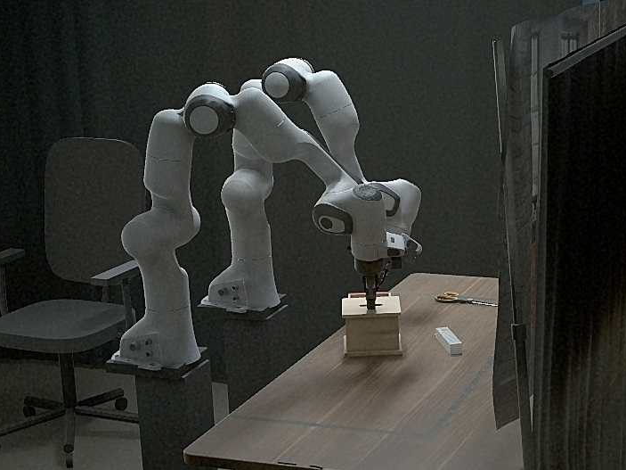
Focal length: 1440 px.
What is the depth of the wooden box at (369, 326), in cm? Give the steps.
Real span ≈ 13.5 cm
Endpoints: (345, 327), (398, 325)
Apparent span = √((398 − 345)² + (327 − 325)²) = 53 px
Depth = focal length × real span / apparent span = 1440 × 13.5 / 53 = 366.8 cm
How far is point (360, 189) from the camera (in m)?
3.46
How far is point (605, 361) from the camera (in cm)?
348.7
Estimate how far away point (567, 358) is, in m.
3.06
